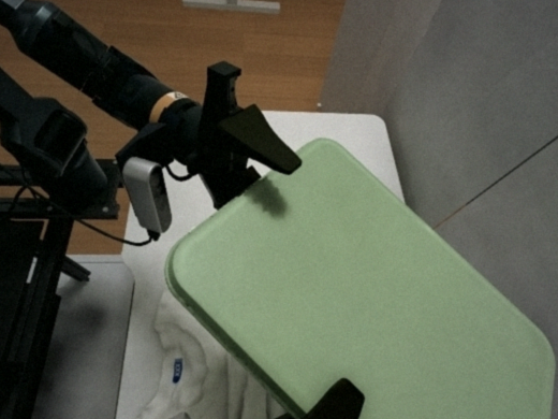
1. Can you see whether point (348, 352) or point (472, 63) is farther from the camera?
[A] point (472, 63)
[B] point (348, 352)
[A] point (472, 63)
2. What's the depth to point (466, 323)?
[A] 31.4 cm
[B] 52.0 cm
[A] 31.4 cm
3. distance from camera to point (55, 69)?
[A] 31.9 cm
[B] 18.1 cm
[A] 31.9 cm
